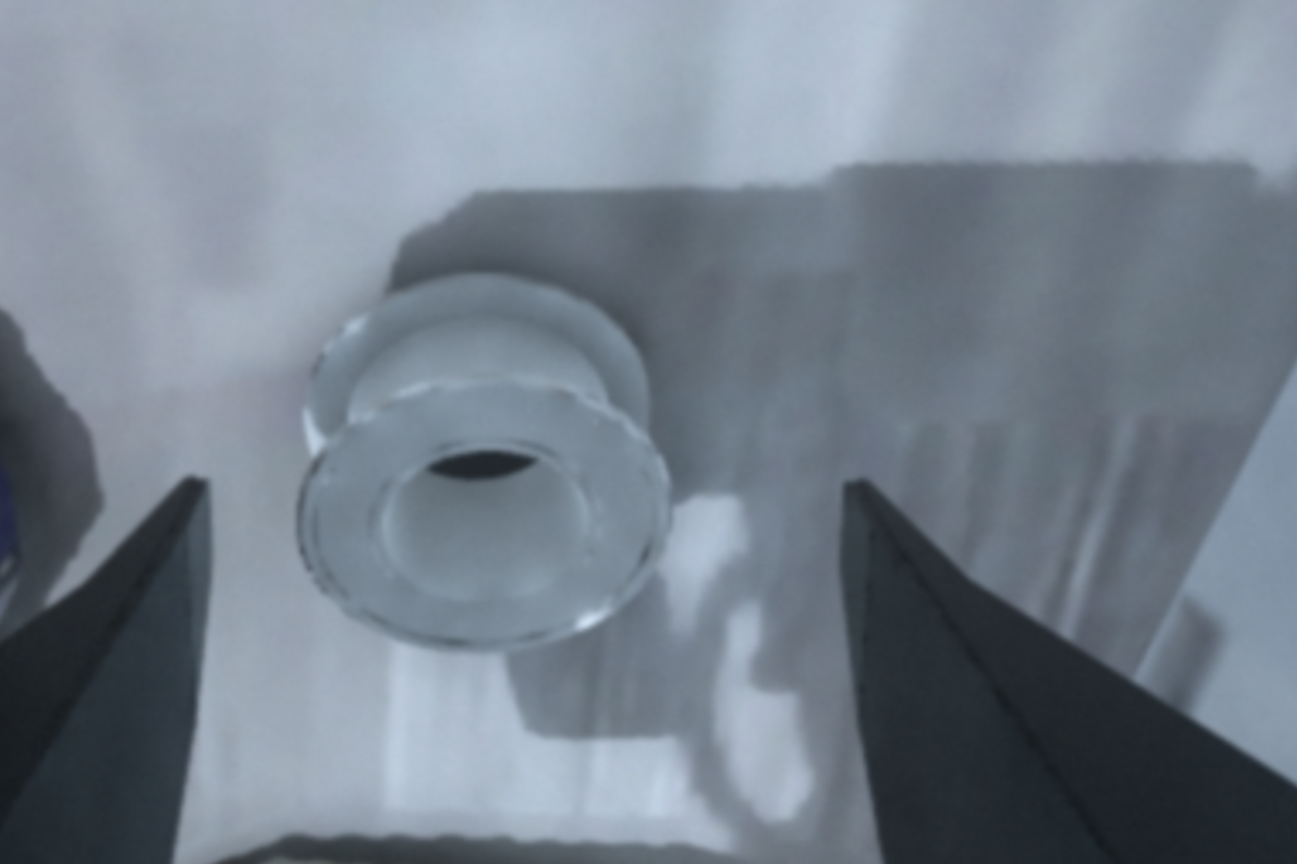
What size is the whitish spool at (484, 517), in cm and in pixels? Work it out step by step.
Physical size ≈ 5.0 cm
Endpoints: (484, 274), (484, 651)
Size in the image = 651 - 274 = 377 px
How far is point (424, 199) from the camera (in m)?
0.181
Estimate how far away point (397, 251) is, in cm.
18.6
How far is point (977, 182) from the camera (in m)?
0.182
